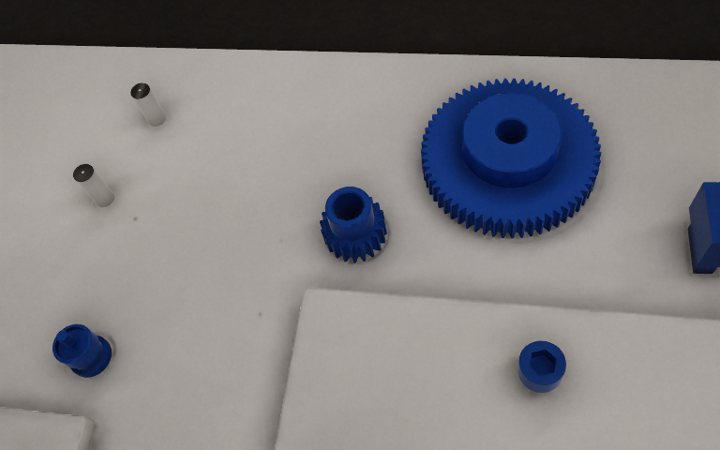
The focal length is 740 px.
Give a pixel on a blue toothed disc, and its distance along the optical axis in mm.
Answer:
(526, 157), 248 mm

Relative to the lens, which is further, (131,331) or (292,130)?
(292,130)

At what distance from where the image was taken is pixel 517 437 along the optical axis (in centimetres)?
21.1

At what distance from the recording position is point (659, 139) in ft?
0.88

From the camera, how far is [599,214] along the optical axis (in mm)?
257

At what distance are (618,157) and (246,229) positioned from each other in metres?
0.14

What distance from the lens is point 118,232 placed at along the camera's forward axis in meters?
0.28

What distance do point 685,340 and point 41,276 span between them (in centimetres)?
22.1

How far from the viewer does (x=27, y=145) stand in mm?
303

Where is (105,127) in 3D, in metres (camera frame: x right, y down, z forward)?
(-0.104, -0.040, 0.302)

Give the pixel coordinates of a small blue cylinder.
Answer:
(536, 376)

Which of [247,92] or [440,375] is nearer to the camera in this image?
[440,375]

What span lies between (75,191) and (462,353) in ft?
0.54

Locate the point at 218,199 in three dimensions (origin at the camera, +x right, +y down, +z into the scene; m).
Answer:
(-0.053, -0.010, 0.279)

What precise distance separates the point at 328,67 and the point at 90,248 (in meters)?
0.12

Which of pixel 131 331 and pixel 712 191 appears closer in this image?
pixel 712 191

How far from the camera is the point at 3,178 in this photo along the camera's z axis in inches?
11.66

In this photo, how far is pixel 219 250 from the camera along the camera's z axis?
0.27 meters

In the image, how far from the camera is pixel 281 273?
0.26m
